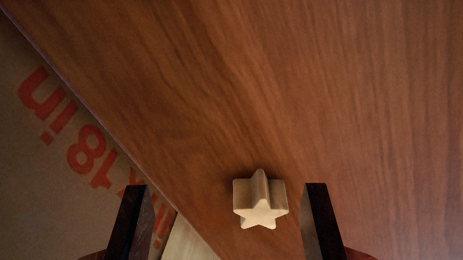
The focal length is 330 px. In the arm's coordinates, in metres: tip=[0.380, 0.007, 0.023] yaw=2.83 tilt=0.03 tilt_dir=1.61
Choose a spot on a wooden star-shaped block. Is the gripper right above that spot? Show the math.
Wooden star-shaped block: at (263, 206)
Where the gripper would land: (226, 93)
Offset right in the image ~ 0.023 m
Offset up in the image ~ -0.067 m
Image right, in the arm's axes = (cos(yaw), sin(yaw)) = (cos(2.83), sin(2.83)) = (-0.952, 0.307)
Image up, in the arm's axes = (-sin(yaw), cos(yaw)) = (-0.307, -0.952)
Move = offset right * image right + offset up * image up = 0.023 * (-0.952, 0.307) + (-0.067) * (-0.307, -0.952) = (-0.001, 0.071) m
New position = tip + move = (0.380, 0.007) + (-0.001, 0.071) = (0.379, 0.078) m
Length of the move = sqrt((-0.001)**2 + 0.071**2) = 0.071 m
Lined up (within 0.02 m)? 0.071 >= 0.02, so no
